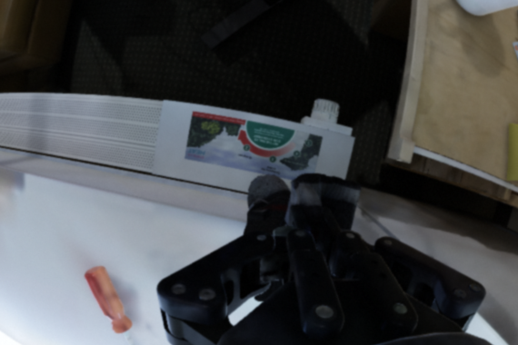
Query: What's the approach-axis offset to the yellow paper note located at (516, 159) from the fingertips? A rough figure will do.
Result: 14 centimeters
Query: What forward distance along the gripper's axis separates the fingertips from the screwdriver located at (115, 308)? A rough figure will do.
Result: 6 centimeters
Query: Is the gripper currently to the right of the yellow paper note located at (516, 159), so that it must move left? Yes or no?
Result: no
Query: how far is the yellow paper note located at (516, 159) off the gripper line vertically in the hand cam
A rough figure will do.
Result: 3 centimeters up
